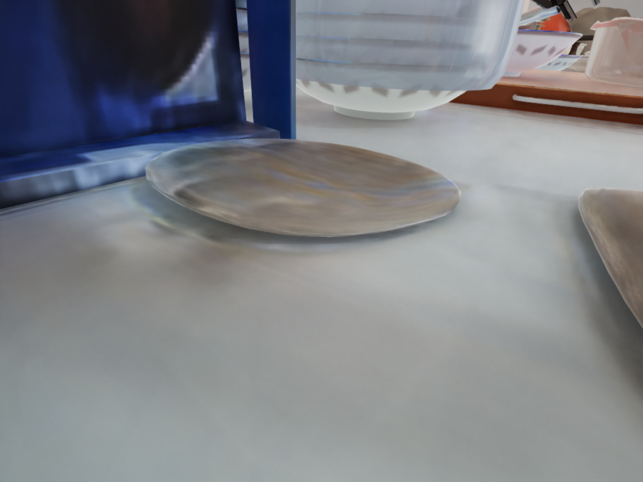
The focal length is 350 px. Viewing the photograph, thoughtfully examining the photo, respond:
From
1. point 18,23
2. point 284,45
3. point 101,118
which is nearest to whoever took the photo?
point 18,23

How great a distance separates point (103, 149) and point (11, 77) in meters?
0.04

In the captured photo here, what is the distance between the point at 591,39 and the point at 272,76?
3.572ft

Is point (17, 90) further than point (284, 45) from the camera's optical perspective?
No

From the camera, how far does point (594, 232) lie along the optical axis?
11.3 cm

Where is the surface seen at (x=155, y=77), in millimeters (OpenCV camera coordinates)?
(-81, -80, 170)

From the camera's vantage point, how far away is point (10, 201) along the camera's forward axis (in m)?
0.12

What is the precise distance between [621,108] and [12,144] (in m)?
0.42

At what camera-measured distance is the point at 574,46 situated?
938 mm

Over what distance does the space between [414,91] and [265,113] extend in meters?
0.10

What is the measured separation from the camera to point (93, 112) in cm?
15.6

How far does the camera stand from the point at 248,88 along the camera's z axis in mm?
321

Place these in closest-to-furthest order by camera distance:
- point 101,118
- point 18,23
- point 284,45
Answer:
point 18,23
point 101,118
point 284,45

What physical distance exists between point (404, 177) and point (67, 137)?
148mm

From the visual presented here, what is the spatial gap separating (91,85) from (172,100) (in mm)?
37

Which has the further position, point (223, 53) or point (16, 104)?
point (223, 53)

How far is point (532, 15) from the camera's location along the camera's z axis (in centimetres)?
79.5

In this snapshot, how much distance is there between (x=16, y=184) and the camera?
0.12m

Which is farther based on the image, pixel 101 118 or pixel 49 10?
pixel 101 118

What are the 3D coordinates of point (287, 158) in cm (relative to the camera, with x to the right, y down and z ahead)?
(-1.4, -3.5, 14.9)

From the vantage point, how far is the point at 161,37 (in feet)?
0.55

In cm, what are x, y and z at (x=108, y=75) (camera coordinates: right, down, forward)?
(-9.5, -7.4, 15.5)

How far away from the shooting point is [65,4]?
13.6cm
